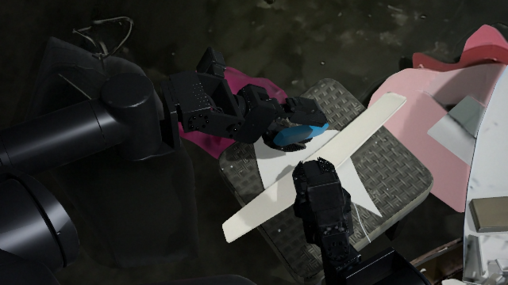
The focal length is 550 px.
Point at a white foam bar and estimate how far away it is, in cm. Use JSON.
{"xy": [359, 132], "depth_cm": 104.1}
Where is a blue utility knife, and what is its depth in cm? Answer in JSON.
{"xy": [311, 131], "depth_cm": 94.1}
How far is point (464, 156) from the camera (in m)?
1.389
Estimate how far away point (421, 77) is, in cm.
150.3
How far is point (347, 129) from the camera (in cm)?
104.7
